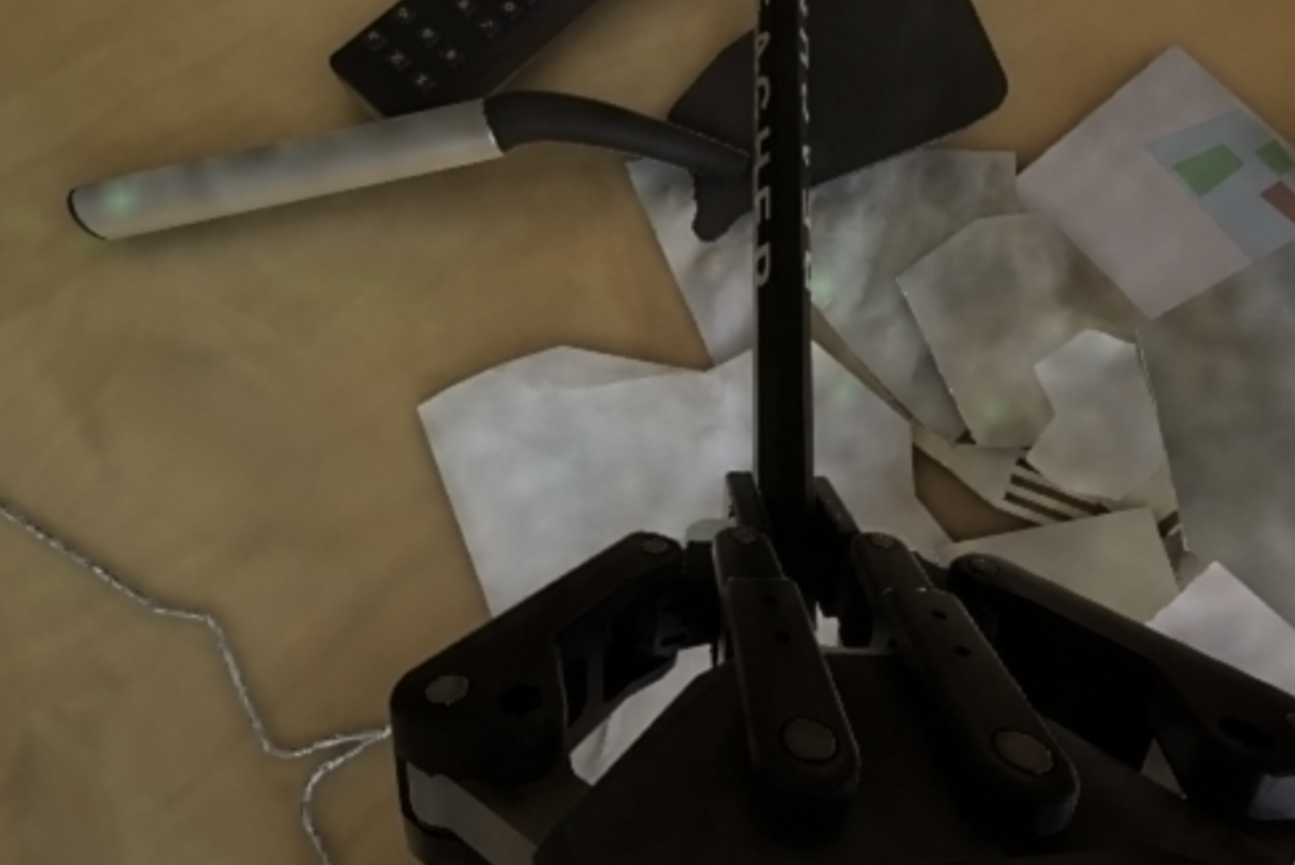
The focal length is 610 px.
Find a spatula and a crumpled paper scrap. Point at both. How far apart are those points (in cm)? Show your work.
Spatula: at (176, 195), depth ≈ 22.4 cm
Crumpled paper scrap: at (1035, 310), depth ≈ 21.4 cm
Gap across the image ≈ 31.1 cm
Depth gap = 22.4 − 21.4 = 1.0 cm
Distance = √(gap across the image² + depth gap²) = √(31.1² + 1.0²) = 31.1 cm
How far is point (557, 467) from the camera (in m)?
0.225
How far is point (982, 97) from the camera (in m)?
0.218
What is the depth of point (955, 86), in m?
0.222
